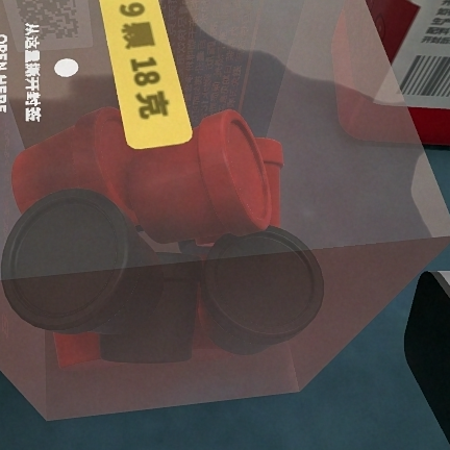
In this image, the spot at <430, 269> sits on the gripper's right.
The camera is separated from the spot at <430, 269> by 206 millimeters.
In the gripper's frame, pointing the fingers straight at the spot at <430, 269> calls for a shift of 87 millimeters to the right and 43 millimeters down.
